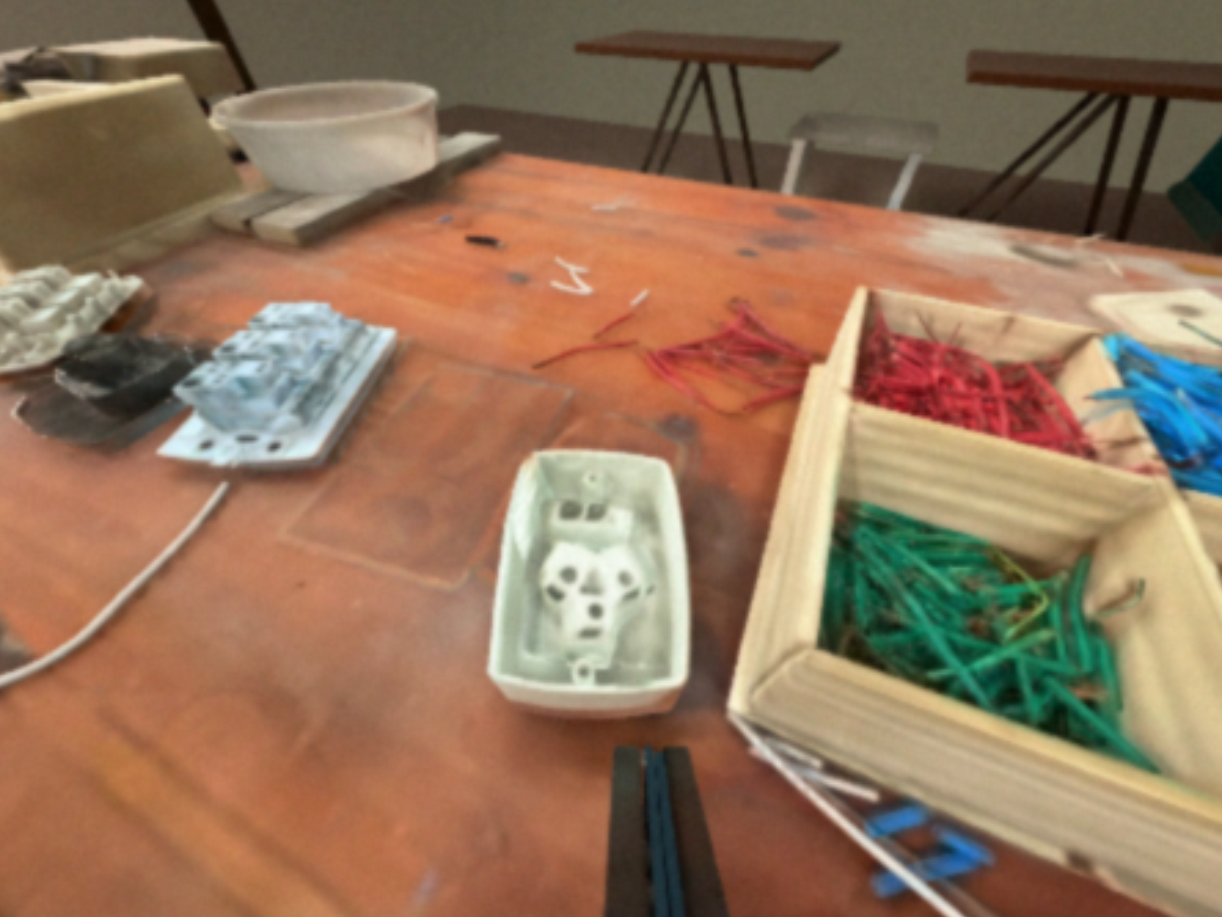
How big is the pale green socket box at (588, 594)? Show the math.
Actual size ~ 9.0 cm
Edges: (588, 452), (588, 718)
Apparent size = 718 - 452 = 266 px
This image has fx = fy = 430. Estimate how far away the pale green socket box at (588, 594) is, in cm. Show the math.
Depth = focal length * actual size / apparent size = 430 * 9.0 / 266 = 14.5 cm
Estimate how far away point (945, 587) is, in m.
0.14
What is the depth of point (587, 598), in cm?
12.9
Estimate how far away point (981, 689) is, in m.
0.11
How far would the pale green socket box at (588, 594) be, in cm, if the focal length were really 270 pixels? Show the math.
Depth = focal length * actual size / apparent size = 270 * 9.0 / 266 = 9.1 cm
